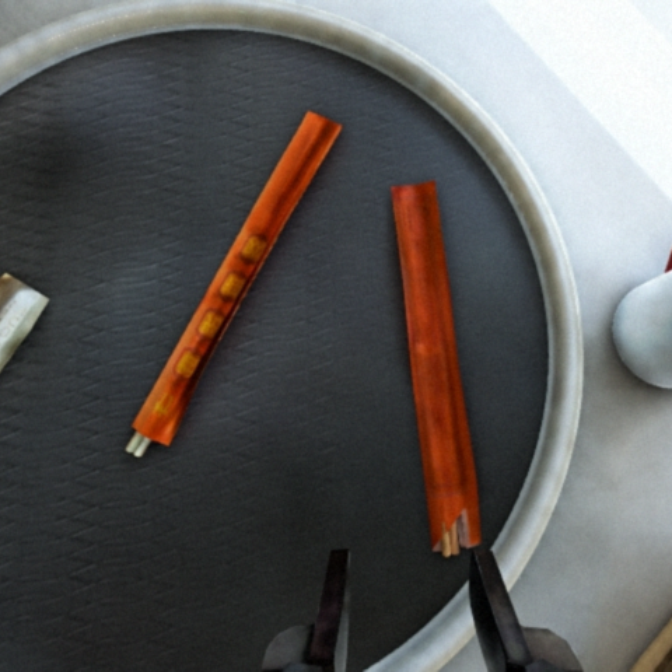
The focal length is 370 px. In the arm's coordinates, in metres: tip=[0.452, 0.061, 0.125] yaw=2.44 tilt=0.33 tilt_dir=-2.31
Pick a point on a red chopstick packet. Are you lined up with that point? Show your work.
Red chopstick packet: pixel (431, 297)
Where the gripper would land: (398, 494)
Error right in the image ≈ 0.020 m
Error up in the image ≈ 0.117 m
Image right, in the arm's axes = (cos(yaw), sin(yaw)) = (cos(2.44), sin(2.44)) = (-0.764, 0.645)
Image up, in the arm's axes = (-sin(yaw), cos(yaw)) = (-0.645, -0.764)
Move = error right × image right + error up × image up = 0.020 × (-0.764, 0.645) + 0.117 × (-0.645, -0.764) = (-0.091, -0.076) m
Target = tip + move = (0.452, 0.061) + (-0.091, -0.076) = (0.361, -0.015) m
Distance to move = √((-0.091)² + (-0.076)²) = 0.119 m
Lined up (within 0.02 m)? 0.119 ≥ 0.02, so no
